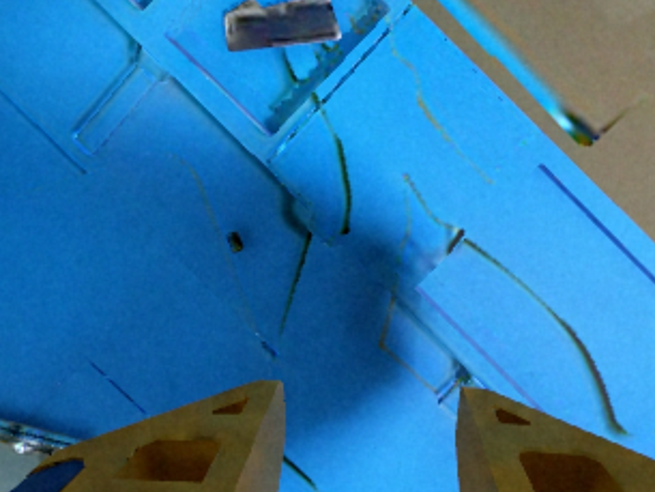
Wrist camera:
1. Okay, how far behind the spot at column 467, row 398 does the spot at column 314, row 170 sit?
About 1.2 inches.
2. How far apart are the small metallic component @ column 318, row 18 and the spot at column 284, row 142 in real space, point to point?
About 1.2 inches.
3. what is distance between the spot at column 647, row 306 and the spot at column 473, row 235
About 1.8 inches.
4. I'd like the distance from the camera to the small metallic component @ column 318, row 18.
About 4.3 inches.
